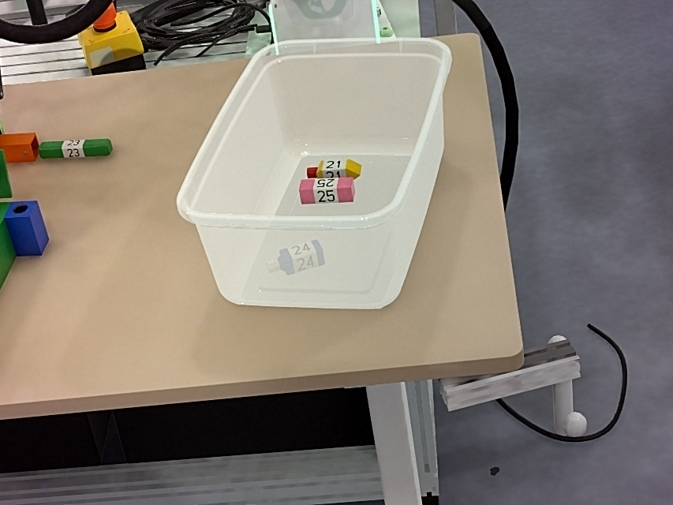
1. what is distance of the green block located at (60,149) to the camera
[meters] A rough figure will do. Reply in plain English.
The camera is 1.6 m from the green block located at (60,149).
2. Which one is closer to the lens, the pink block located at (326,189) or the spot at pixel (136,28), in this image? Reply in plain English.
the pink block located at (326,189)
3. How far back from the lens is the spot at pixel (611,295)? [meters] A rough figure will do. Reply in plain English.
About 2.7 m from the camera.
4. Q: distance between the pink block located at (326,189) and the white storage bin located at (269,150)? [meters] A rough figure will do. Reply in plain English.
Around 0.1 m.
5. Estimate how far from the lens the spot at pixel (524,413) is. [meters] A rough figure will do. Reply in plain English.
2.5 m from the camera.
6. Could you estimate how far the white storage bin located at (269,150) is from the camera? [meters] A rough figure will do. Reply in plain English.
About 1.5 m.
